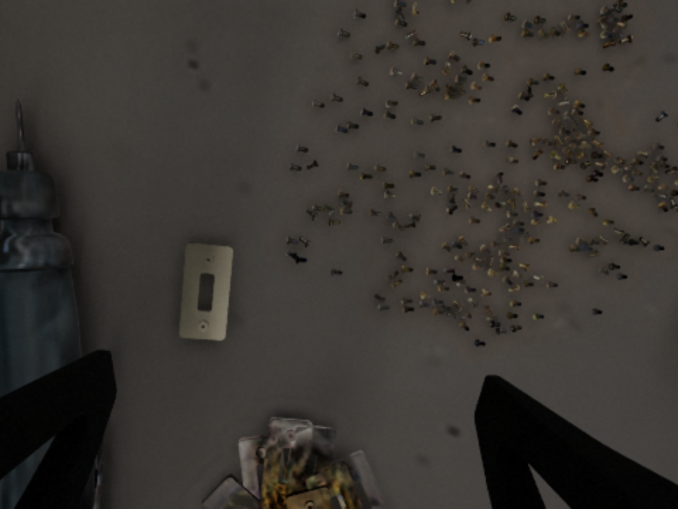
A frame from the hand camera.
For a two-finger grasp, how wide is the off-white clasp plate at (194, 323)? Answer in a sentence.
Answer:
I'd put it at 22 millimetres.
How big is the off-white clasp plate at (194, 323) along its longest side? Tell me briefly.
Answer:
close to 47 millimetres
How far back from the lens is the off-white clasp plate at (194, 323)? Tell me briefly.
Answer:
232 millimetres from the camera.
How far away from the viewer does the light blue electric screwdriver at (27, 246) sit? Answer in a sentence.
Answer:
It's about 193 millimetres away.
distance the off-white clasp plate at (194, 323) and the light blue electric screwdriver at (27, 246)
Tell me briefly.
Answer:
Close to 79 millimetres.
